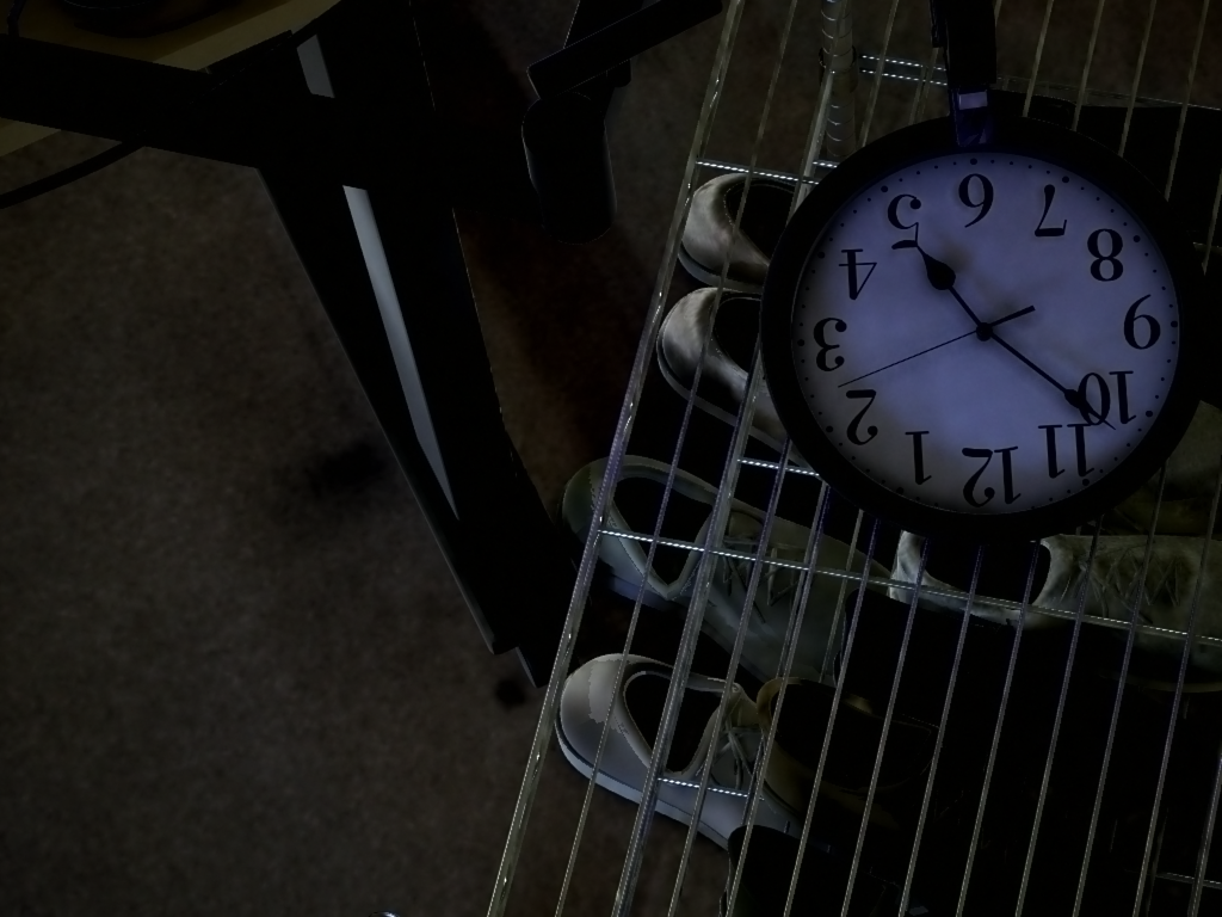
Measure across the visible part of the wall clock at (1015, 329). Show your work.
True size ≈ 24.9 cm
Opposite edges: (758, 329), (1212, 329)
Size in pixels = 1212 − 758 = 454 px
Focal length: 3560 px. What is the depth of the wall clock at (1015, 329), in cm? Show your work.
Depth = focal length × true size ÷ size in pixels = 3560 × 24.9 ÷ 454 = 195.3 cm
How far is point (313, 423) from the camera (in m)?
2.684
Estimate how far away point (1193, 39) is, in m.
2.755
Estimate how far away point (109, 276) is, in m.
2.749
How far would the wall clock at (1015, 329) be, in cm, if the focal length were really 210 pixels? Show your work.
Depth = focal length × true size ÷ size in pixels = 210 × 24.9 ÷ 454 = 11.5 cm
